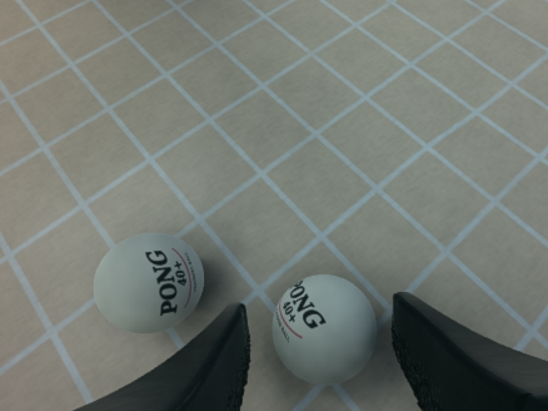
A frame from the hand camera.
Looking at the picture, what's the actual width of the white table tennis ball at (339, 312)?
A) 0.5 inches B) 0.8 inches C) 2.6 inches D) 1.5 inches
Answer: D
